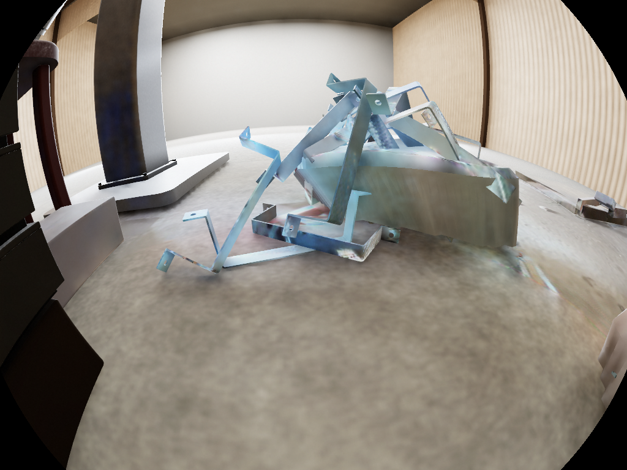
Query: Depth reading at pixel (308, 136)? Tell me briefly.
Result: 25.1 cm, roughly.
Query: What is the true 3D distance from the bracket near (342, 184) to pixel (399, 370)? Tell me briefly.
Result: Roughly 14.7 cm.
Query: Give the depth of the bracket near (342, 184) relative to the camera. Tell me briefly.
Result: Depth: 19.2 cm.
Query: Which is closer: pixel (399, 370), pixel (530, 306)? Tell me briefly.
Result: Pretty sure it's pixel (399, 370).
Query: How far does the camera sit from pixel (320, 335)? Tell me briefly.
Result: Estimated at 15.2 cm.
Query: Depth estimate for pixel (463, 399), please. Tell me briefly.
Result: Roughly 9.5 cm from the viewpoint.
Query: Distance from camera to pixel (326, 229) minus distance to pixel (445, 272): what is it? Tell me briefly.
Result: 8.7 cm behind.
